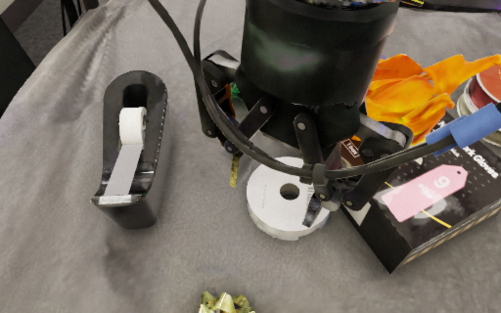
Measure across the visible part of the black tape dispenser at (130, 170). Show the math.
Actual size ≈ 16.1 cm
Edge pixels: (124, 228), (143, 70)
Size in the image = √((143 - 124)² + (228 - 70)²) = 159 px
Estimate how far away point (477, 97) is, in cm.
41.5
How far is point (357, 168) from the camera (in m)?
0.18
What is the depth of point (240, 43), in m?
0.52
